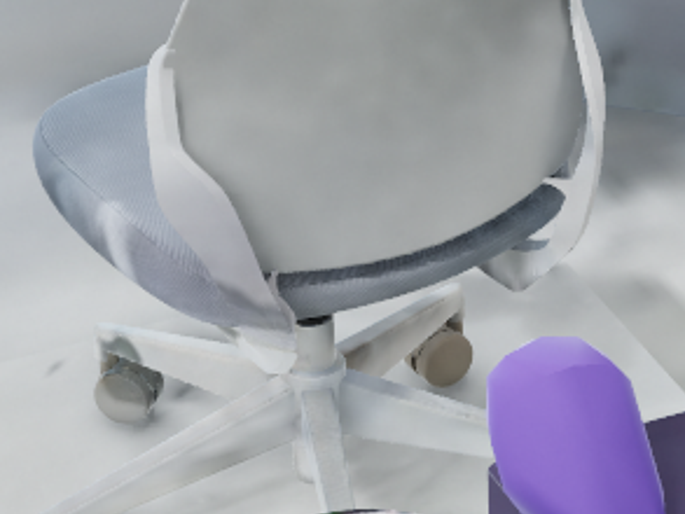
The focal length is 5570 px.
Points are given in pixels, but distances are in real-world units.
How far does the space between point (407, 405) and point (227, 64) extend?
550 millimetres

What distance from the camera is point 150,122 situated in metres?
5.160

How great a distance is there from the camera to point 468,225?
528.5cm

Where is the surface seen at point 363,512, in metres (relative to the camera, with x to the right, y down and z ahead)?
(0.017, 0.210, 4.568)

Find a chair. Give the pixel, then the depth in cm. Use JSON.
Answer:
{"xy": [220, 190], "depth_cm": 515.4}

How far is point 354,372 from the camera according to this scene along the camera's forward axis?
218.47 inches

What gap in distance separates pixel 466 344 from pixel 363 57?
0.736m

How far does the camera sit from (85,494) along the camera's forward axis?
5487 mm

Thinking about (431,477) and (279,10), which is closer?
(279,10)

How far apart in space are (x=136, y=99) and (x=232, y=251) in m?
0.409

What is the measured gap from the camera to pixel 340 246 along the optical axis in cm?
523.1

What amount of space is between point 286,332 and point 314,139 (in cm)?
18.3

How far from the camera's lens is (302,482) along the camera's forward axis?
18.727ft

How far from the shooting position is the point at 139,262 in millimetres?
5296

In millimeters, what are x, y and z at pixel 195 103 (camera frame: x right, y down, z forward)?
(-136, -141, 5154)

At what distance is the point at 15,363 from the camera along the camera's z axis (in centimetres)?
592.1

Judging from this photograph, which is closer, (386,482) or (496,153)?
(496,153)
